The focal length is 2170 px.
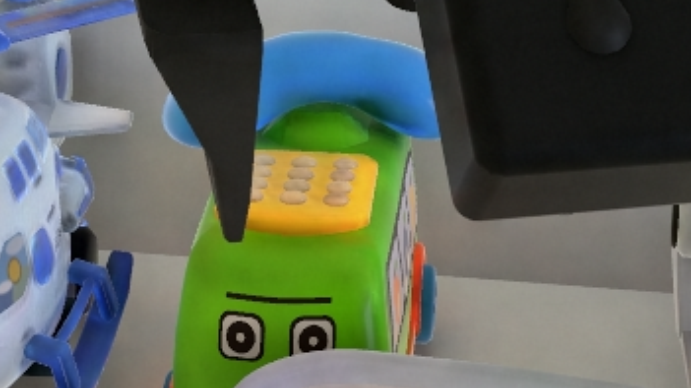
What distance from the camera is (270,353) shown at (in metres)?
0.549

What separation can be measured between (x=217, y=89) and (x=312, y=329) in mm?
170

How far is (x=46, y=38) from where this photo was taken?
0.655 m

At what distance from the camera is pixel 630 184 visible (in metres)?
0.315

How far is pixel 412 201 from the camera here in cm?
62.7

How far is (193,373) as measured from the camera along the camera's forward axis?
0.553 metres

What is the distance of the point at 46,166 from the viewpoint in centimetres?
57.7

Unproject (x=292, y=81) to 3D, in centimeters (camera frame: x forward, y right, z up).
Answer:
(60.1, -1.5, 3.1)

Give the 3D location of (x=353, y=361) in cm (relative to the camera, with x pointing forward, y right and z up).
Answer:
(52.1, 0.2, -4.0)

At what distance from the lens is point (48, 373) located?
57.7 cm

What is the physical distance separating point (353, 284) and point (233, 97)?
0.164 metres

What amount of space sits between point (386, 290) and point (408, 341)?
62mm

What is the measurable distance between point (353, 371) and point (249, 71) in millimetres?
153

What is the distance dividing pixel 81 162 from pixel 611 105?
31.8 cm

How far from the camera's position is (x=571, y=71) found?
30.9 cm

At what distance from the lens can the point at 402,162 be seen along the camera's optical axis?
2.010 feet

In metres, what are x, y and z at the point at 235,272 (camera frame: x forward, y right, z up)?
(0.551, -0.028, -0.020)
